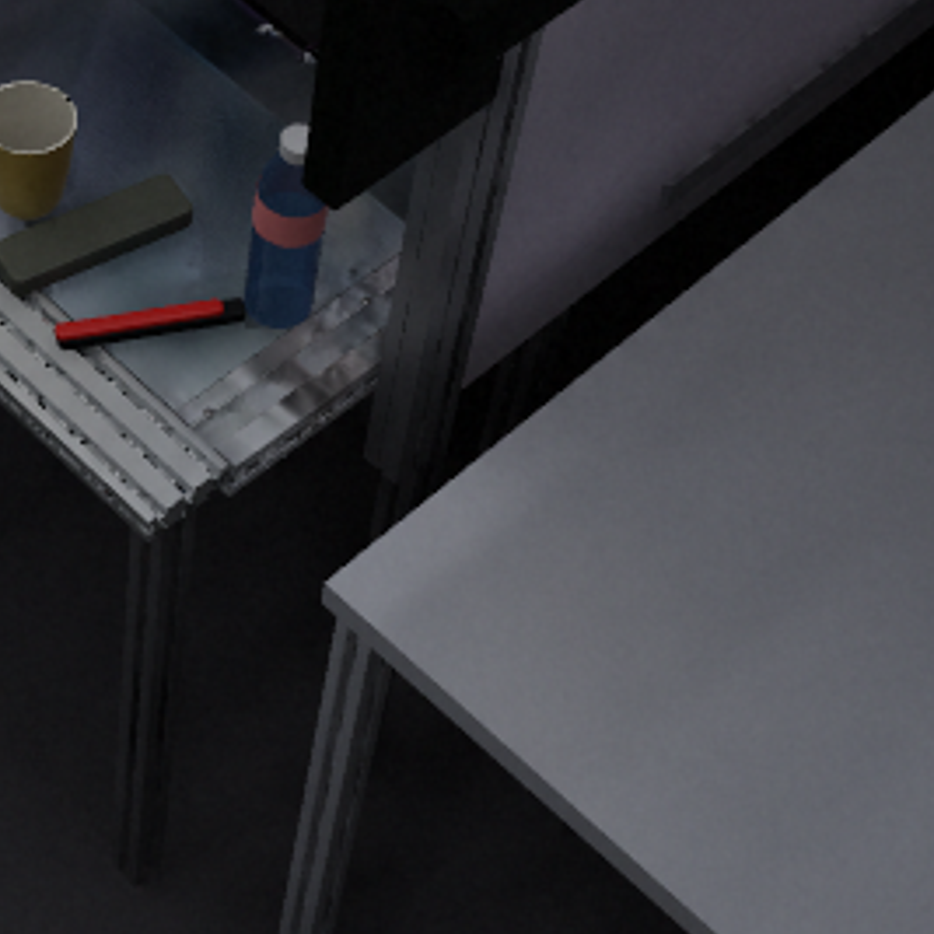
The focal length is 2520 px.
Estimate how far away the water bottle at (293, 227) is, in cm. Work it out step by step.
Physical size ≈ 6.1 cm
Edge pixels: (251, 223), (324, 231)
Apparent size = √((324 − 251)² + (231 − 223)²) = 73 px
Distance = focal length × physical size ÷ apparent size = 2520 × 6.1 ÷ 73 = 210.6 cm
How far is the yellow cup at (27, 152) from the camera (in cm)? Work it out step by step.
Physical size ≈ 12.0 cm
Edge pixels: (27, 81), (27, 220)
Apparent size = 220 − 81 = 139 px
Distance = focal length × physical size ÷ apparent size = 2520 × 12.0 ÷ 139 = 217.6 cm
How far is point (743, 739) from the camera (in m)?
1.967
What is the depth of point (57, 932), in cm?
263.4
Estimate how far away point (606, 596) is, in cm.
203.6
